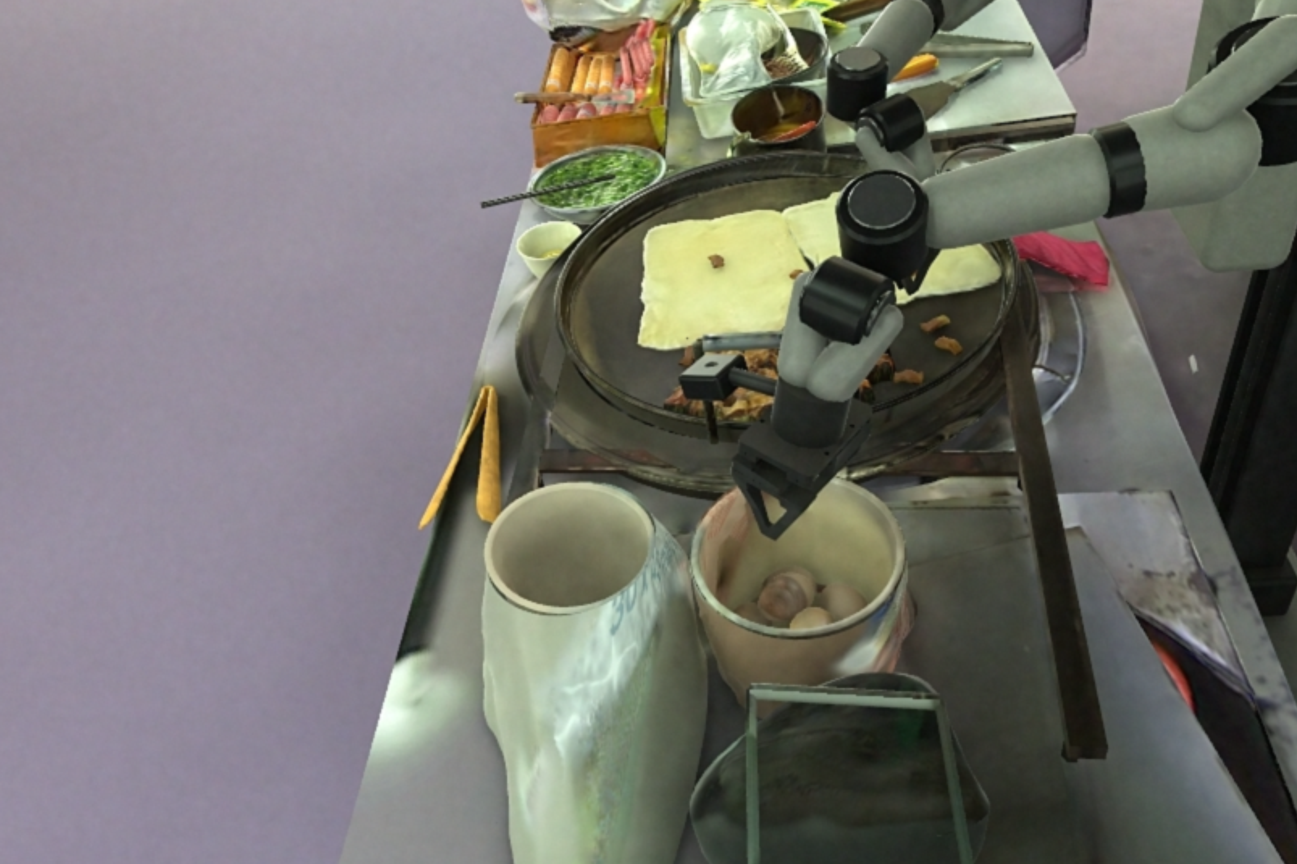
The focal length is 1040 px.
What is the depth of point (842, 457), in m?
0.806
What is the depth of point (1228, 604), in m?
0.978
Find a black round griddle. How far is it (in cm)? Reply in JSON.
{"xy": [608, 294], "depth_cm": 139.7}
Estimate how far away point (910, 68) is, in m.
1.778
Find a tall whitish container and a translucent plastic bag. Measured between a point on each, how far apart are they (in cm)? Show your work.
Tall whitish container: pixel (612, 758), depth ~ 84.4 cm
Translucent plastic bag: pixel (713, 31), depth ~ 180.5 cm
Difference across the image ~ 94.1 cm
Depth difference = 180.5 - 84.4 = 96.1 cm
Distance = sqrt(difference across the image**2 + depth difference**2) = sqrt(94.1**2 + 96.1**2) = 134.5 cm
